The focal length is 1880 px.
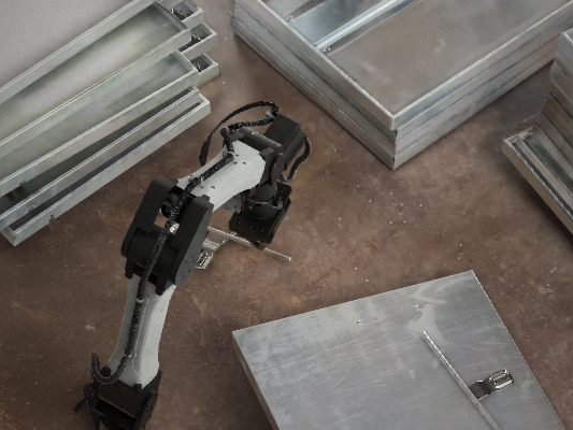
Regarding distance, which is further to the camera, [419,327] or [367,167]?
[367,167]

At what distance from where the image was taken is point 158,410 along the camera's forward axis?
287.7cm

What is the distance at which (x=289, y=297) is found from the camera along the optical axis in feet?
9.87

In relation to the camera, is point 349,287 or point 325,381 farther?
point 349,287

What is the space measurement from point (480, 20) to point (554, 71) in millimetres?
321

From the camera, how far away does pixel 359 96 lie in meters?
3.13

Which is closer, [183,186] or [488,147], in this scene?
[183,186]

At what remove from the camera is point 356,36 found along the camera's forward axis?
323.4 cm

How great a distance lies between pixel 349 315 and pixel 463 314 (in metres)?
0.19

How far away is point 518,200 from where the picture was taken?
3139 millimetres

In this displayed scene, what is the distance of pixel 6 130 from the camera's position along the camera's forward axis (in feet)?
9.65

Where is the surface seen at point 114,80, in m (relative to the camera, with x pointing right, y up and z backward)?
(-0.274, 0.215, -2.990)

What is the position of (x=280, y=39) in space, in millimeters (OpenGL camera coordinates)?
(-11, 306, -3263)

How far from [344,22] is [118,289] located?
63.3 centimetres

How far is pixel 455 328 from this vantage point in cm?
293.5

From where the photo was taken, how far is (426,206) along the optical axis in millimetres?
3125

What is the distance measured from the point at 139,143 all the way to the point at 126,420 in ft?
1.89
